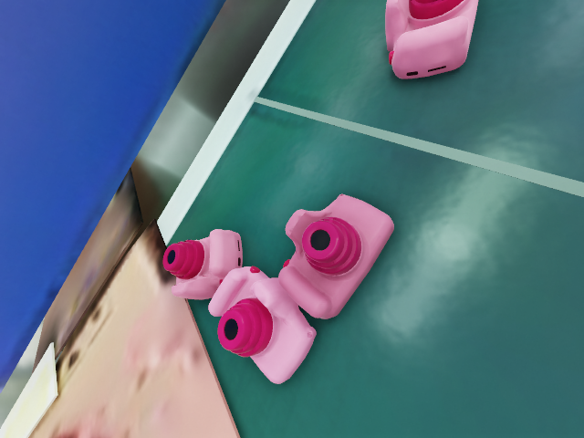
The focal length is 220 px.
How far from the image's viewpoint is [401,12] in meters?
0.152

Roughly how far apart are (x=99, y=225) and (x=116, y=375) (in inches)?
10.60

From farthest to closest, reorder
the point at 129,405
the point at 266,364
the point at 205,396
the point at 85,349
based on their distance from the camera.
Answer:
the point at 85,349 > the point at 129,405 > the point at 205,396 > the point at 266,364

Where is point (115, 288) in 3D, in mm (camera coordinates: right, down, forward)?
(-234, 93, 291)

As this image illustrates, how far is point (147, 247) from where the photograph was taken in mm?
280

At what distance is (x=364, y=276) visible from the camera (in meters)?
0.139

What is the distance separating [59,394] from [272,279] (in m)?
0.367

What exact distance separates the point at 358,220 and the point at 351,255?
0.090ft

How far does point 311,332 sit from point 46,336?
496 millimetres

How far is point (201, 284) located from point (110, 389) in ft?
0.590

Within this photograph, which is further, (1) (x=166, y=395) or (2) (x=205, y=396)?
(1) (x=166, y=395)

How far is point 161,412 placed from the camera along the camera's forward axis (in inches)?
7.55

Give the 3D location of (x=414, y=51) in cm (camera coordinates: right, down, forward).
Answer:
(8.1, -11.1, 14.5)

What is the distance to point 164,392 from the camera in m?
0.196

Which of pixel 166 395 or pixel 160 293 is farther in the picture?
pixel 160 293

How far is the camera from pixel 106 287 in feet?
0.997

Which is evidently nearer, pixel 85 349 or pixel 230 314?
pixel 230 314

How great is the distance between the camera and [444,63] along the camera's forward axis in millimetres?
146

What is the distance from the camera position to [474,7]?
0.141 metres

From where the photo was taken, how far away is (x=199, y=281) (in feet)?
0.614

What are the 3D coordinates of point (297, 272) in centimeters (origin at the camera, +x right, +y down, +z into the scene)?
(0.3, 3.6, 14.7)

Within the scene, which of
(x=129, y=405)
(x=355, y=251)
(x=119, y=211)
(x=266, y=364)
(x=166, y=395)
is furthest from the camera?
(x=119, y=211)

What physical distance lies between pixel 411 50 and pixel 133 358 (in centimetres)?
36.7
